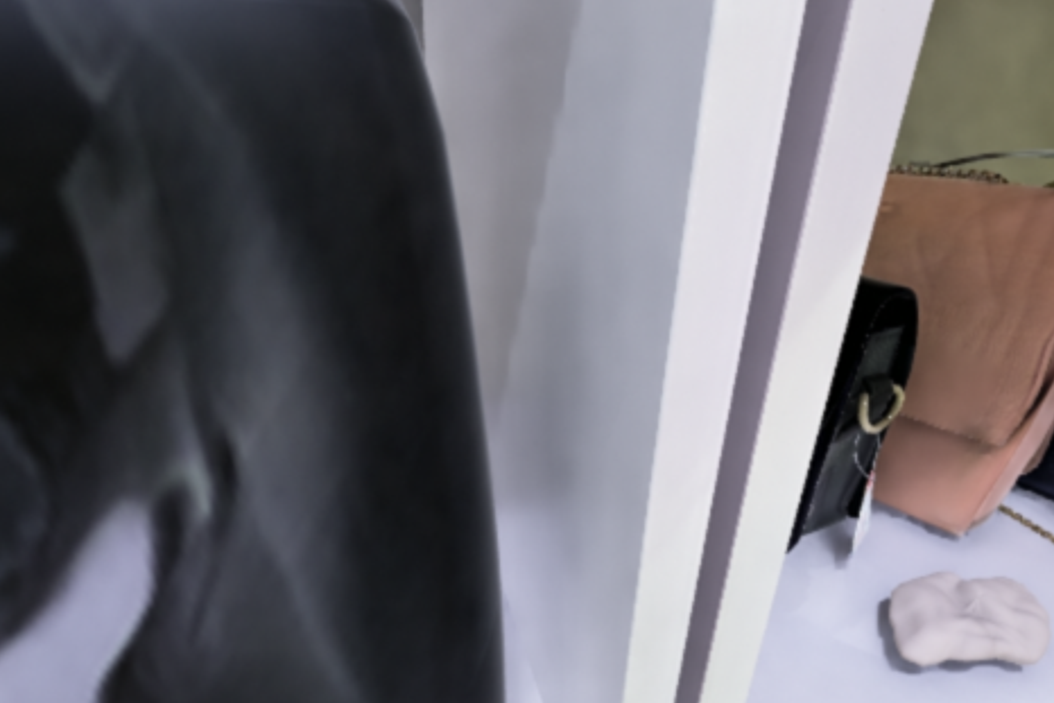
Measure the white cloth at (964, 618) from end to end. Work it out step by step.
True size ≈ 6.7 cm
Edge pixels: (889, 620), (1049, 616)
Size in pixels = √((1049 − 889)² + (620 − 616)²) = 160 px
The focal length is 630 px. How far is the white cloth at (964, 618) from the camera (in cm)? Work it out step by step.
Depth = focal length × true size ÷ size in pixels = 630 × 6.7 ÷ 160 = 26.4 cm
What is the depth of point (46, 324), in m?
0.079
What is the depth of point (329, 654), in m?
0.125
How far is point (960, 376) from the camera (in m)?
0.319
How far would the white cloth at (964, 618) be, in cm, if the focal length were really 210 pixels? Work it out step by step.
Depth = focal length × true size ÷ size in pixels = 210 × 6.7 ÷ 160 = 8.8 cm
